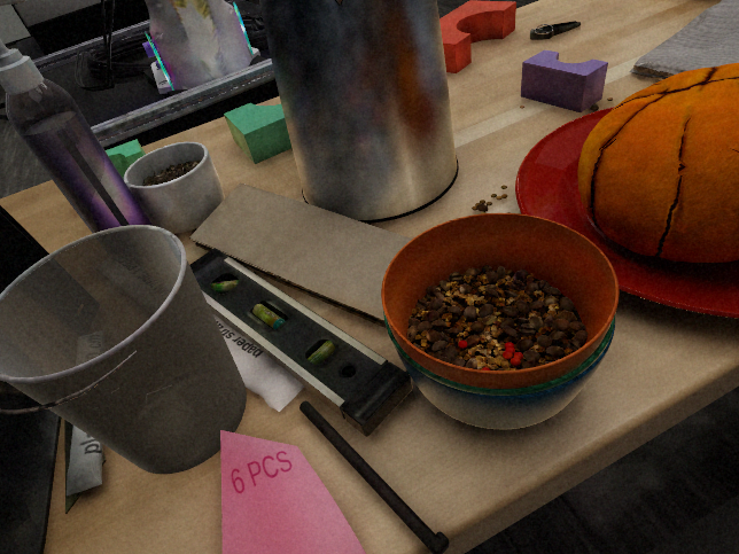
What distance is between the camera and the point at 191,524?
0.840 feet

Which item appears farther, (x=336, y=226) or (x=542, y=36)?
(x=542, y=36)

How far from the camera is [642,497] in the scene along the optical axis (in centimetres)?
111.8

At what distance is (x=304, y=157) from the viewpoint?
16.06 inches

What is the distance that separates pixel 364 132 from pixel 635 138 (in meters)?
0.18

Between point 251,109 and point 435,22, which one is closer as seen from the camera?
point 435,22

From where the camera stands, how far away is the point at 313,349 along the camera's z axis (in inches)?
12.39

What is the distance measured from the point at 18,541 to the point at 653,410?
1.156ft

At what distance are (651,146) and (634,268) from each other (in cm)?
7.8

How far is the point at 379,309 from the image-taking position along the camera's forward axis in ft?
1.08

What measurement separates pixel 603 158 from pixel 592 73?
22.1 centimetres

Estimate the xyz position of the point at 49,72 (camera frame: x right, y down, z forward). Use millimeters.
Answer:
(-720, -459, 1075)

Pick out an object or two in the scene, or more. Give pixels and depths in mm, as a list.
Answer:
- red block (458, 24): 649 mm
- light grey bucket (174, 390): 232 mm
- orange bowl (469, 319): 282 mm
- orange pumpkin (724, 147): 259 mm
- purple block (561, 78): 493 mm

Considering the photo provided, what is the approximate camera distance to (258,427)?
293 millimetres

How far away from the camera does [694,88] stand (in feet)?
0.96

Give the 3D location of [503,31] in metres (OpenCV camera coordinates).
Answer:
(0.183, -0.336, 0.667)

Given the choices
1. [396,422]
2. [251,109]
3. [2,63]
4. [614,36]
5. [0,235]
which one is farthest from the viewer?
[614,36]

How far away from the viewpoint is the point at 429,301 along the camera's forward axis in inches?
11.93
